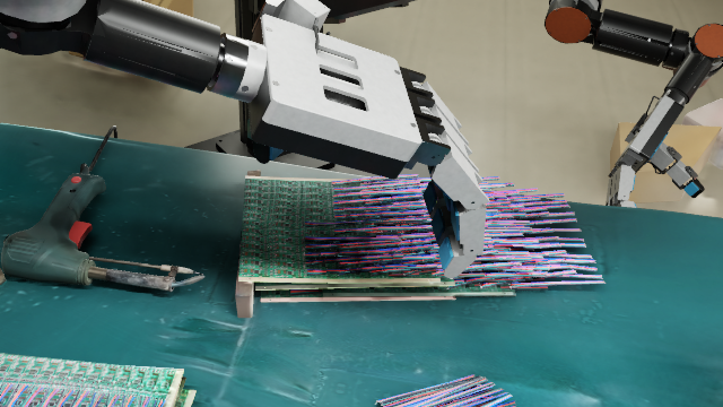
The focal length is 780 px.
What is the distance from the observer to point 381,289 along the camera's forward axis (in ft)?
2.56

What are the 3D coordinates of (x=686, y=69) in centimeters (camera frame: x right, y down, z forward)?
(55.6, -22.9, 134.0)

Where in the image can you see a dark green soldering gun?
[34, 254]

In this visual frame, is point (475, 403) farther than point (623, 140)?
No

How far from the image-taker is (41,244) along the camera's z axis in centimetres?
76.1

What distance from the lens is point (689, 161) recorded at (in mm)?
2129

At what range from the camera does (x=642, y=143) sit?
4.208 ft

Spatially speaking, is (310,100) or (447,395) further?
(447,395)

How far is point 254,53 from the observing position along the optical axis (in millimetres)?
520

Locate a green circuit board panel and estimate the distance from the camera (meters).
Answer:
(312,199), 0.852 meters

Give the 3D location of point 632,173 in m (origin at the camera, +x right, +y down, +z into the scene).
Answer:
(0.441, -0.049, 1.277)

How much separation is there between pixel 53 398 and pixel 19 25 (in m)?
0.30

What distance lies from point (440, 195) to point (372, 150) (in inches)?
6.72

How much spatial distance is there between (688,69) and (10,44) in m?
1.17

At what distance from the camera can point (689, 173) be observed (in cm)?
137.6

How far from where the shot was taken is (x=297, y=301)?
770 millimetres

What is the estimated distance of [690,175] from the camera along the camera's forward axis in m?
1.38

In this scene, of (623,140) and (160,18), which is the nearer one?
(160,18)

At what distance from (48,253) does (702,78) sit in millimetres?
1093
